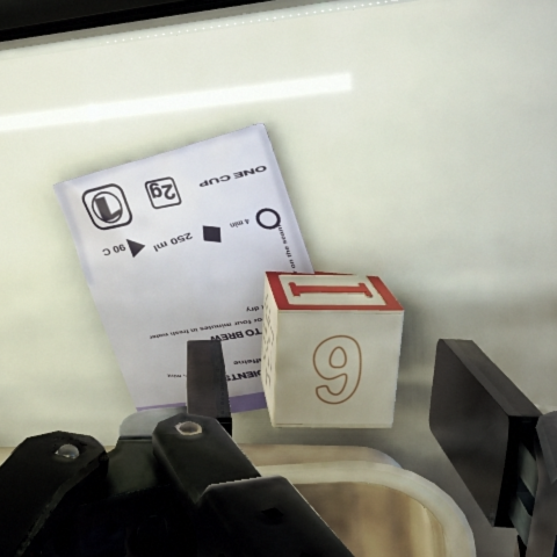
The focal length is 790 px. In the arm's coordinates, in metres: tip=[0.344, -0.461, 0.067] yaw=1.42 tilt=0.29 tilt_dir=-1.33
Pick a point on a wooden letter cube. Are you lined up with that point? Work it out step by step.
Wooden letter cube: at (345, 317)
Spot straight below the gripper: (326, 353)
Offset right in the image ≈ 0.003 m
Offset up in the image ≈ 0.009 m
Image right, in the arm's axes = (cos(yaw), sin(yaw)) = (cos(1.42), sin(1.42)) = (0.150, 0.989)
Image up, in the arm's axes = (-sin(yaw), cos(yaw)) = (-0.989, 0.150)
Move = offset right * image right + offset up * image up = 0.003 * (0.150, 0.989) + 0.009 * (-0.989, 0.150) = (-0.008, 0.004) m
New position = tip + move = (0.344, -0.461) + (-0.008, 0.004) = (0.336, -0.457) m
Length of the move = sqrt((-0.008)^2 + 0.004^2) = 0.009 m
Lined up (within 0.02 m)? 0.009 < 0.02, so yes
